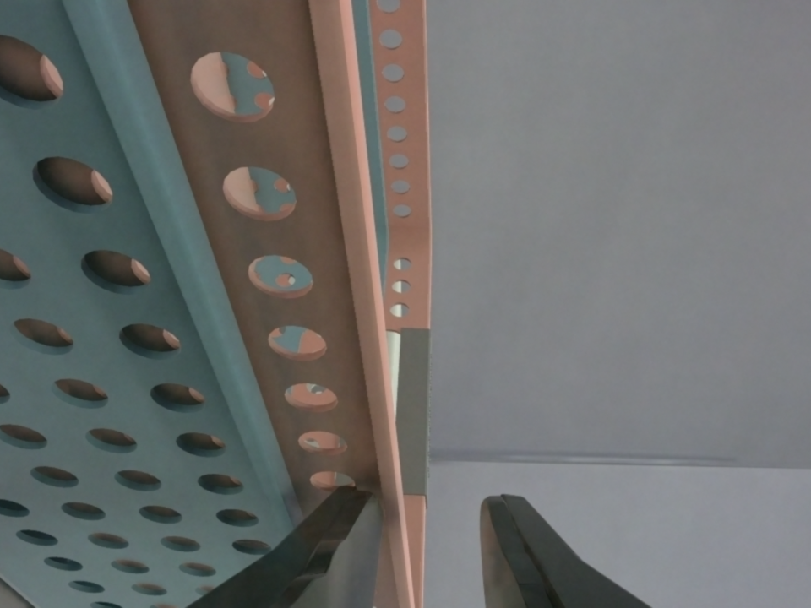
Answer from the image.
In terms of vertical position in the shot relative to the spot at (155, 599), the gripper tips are further up.
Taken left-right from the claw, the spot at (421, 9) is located 0.2 inches to the left.
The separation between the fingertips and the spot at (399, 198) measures 8.9 inches.
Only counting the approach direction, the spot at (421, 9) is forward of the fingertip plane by 8.0 inches.
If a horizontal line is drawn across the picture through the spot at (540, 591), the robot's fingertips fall above it.
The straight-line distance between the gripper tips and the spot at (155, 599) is 3.9 inches.
